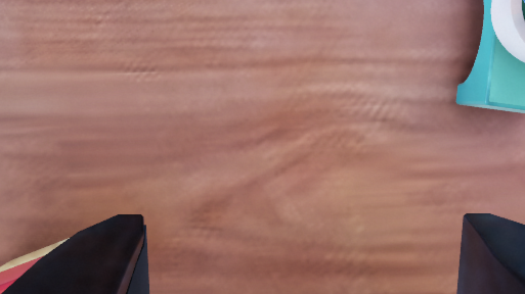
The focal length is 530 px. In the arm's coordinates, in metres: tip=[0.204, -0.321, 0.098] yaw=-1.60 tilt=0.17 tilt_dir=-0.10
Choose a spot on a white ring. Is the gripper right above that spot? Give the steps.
White ring: pixel (502, 4)
Where the gripper would land: (282, 178)
Offset right in the image ≈ 0.074 m
Offset up in the image ≈ 0.065 m
Image right, in the arm's axes = (cos(yaw), sin(yaw)) = (cos(-1.60), sin(-1.60)) = (-0.029, -1.000)
Image up, in the arm's axes = (-sin(yaw), cos(yaw)) = (1.000, -0.029)
Move = offset right * image right + offset up * image up = 0.074 * (-0.029, -1.000) + 0.065 * (1.000, -0.029) = (0.063, -0.076) m
Target = tip + move = (0.204, -0.321) + (0.063, -0.076) = (0.267, -0.397) m
Distance to move = sqrt(0.063^2 + (-0.076)^2) = 0.099 m
Lined up (within 0.02 m)? 0.099 >= 0.02, so no
